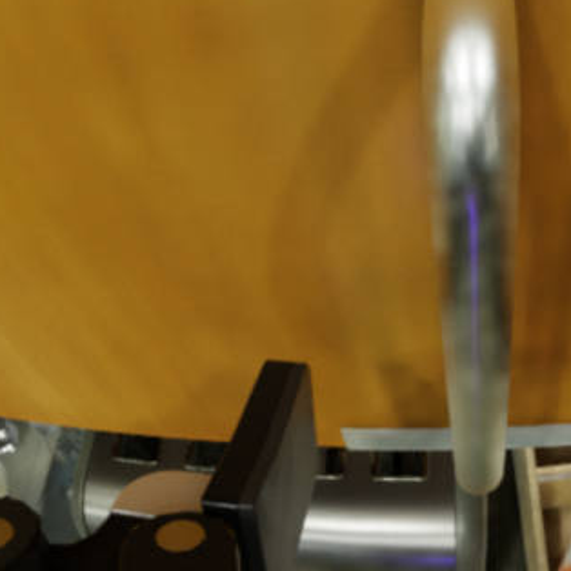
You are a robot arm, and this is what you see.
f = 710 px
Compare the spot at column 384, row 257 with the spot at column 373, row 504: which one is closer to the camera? the spot at column 384, row 257
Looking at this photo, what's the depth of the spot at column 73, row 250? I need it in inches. 5.3 inches
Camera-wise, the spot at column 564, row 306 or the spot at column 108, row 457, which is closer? the spot at column 564, row 306
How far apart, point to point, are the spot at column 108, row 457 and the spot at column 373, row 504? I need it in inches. 7.6 inches
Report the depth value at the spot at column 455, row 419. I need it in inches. 3.8 inches
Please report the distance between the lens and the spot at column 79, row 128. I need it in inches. 4.2 inches
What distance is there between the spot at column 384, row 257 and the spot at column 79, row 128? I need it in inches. 2.2 inches
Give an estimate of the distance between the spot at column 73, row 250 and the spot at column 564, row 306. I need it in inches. 3.7 inches
